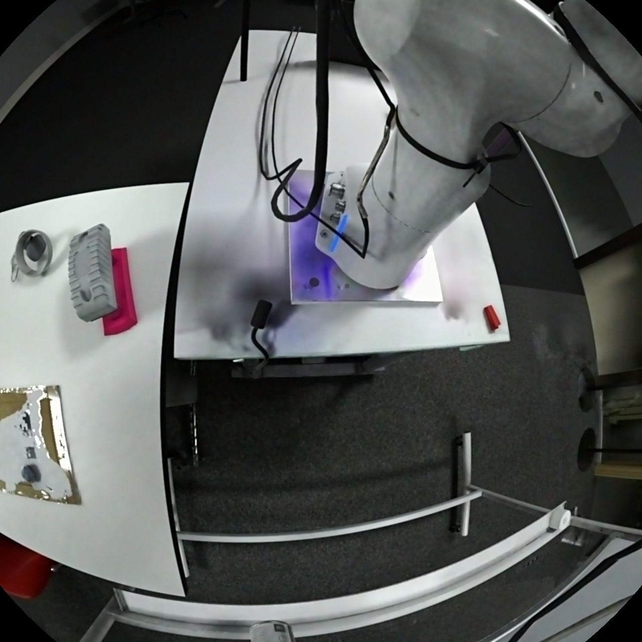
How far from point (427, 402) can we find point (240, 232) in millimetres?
1117

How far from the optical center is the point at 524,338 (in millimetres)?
1421

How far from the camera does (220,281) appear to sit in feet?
1.337

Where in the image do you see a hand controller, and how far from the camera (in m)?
[24, 239], 0.315 m

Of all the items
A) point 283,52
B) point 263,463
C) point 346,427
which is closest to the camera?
point 283,52

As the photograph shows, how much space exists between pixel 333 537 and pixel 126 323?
46.08 inches

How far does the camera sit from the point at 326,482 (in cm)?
104.8

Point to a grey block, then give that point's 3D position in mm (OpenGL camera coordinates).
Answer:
[86,279], at (-311, 56, -289)

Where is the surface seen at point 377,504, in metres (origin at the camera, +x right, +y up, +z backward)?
(0.246, -0.799, -1.058)

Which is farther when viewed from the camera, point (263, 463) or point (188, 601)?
point (263, 463)

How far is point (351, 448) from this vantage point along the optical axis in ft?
3.616

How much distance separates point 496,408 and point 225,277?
1.477m

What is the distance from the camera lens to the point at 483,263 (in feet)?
1.694

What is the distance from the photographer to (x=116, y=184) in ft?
3.862

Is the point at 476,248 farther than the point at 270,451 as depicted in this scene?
No

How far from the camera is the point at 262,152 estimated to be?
1.579 feet

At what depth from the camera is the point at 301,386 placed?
112.8 cm

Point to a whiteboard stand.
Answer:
(189,612)

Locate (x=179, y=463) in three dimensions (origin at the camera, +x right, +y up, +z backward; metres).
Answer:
(-0.569, -0.573, -0.956)

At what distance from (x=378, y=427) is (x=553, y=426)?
1286 mm
